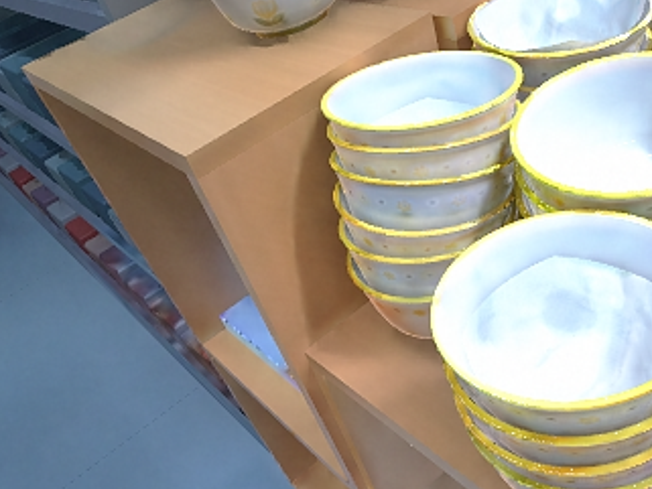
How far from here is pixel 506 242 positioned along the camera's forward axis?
32.1cm

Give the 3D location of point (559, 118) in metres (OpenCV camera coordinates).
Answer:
(0.142, -0.073, 0.385)

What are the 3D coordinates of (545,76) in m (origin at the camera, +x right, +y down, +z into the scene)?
(0.141, -0.104, 0.411)

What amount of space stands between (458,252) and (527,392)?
0.362 ft

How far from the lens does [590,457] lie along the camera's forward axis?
0.843 ft

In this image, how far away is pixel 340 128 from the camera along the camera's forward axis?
37.9cm

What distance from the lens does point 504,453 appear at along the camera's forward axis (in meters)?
0.276

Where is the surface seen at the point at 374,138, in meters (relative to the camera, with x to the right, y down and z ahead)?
(0.029, -0.056, 0.362)

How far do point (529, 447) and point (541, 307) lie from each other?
0.085 meters

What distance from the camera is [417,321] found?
422 mm

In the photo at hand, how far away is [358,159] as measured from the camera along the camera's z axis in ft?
1.239

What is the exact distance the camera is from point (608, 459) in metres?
0.260

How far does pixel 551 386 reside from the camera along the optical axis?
0.968 feet

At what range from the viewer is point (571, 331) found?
31.8cm
